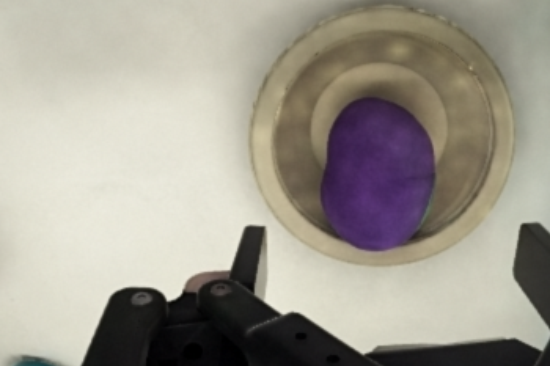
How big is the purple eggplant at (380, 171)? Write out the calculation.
Actual span ~ 8.4 cm
Opposite edges: (368, 250), (391, 102)
Span in pixels = sqrt((391 - 368)**2 + (250 - 102)**2) = 150 px
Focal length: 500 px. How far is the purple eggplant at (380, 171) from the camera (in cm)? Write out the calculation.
Distance from the camera = focal length * actual span / span in pixels = 500 * 8.4 / 150 = 28.0 cm
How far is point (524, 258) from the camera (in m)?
0.152
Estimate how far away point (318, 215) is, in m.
0.308
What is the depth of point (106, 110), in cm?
32.2
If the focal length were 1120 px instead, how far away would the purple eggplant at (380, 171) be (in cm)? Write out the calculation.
Distance from the camera = focal length * actual span / span in pixels = 1120 * 8.4 / 150 = 62.7 cm
